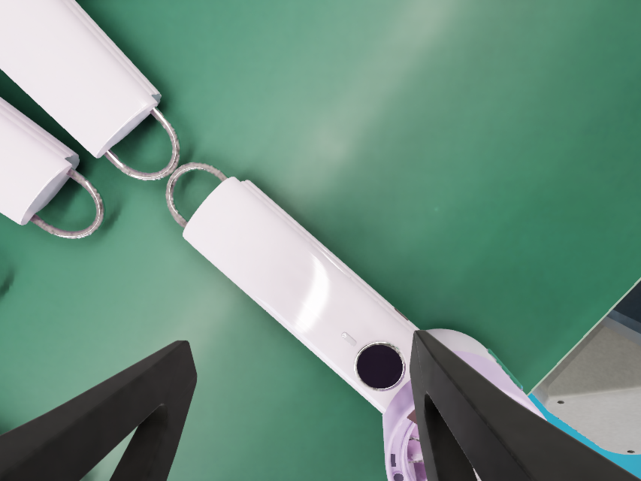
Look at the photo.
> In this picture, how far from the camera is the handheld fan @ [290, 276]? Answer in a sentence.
The camera is 138 millimeters from the handheld fan @ [290, 276].
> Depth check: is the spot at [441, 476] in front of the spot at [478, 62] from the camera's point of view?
yes
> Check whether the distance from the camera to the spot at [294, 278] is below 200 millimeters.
yes
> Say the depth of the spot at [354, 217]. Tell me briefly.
Roughly 164 millimeters from the viewpoint.
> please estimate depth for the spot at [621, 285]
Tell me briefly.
About 164 millimeters.
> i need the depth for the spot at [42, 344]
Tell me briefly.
Maybe 185 millimeters.
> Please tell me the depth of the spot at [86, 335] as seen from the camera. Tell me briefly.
Around 183 millimeters.
